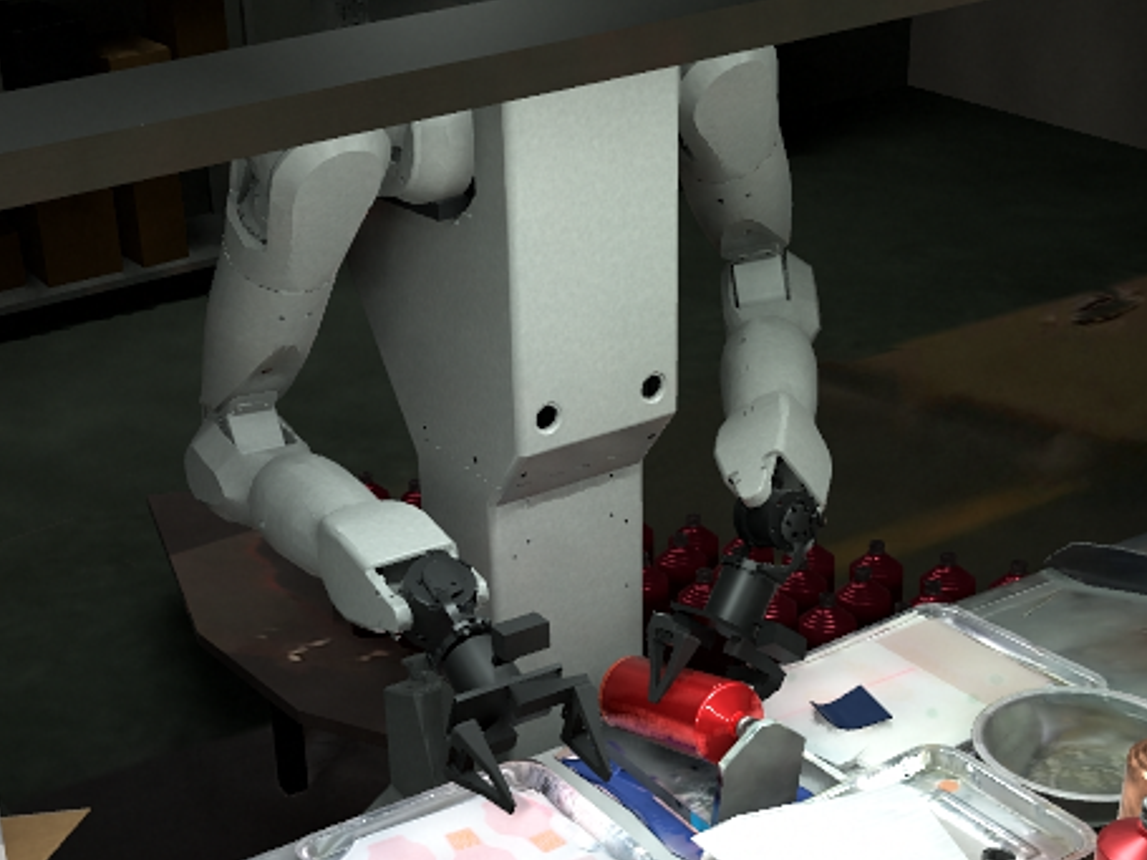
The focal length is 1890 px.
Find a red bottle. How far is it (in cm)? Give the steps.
Pixel: (707, 717)
Endpoints: (665, 748), (692, 668)
Apparent span = √((692 - 665)² + (748 - 668)²) = 84 px
True span ≈ 8.4 cm
Distance = focal length × true span / apparent span = 1890 × 8.4 / 84 = 189.0 cm
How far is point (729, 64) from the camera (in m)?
1.810
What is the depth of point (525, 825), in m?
1.850
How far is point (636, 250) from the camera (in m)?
1.758
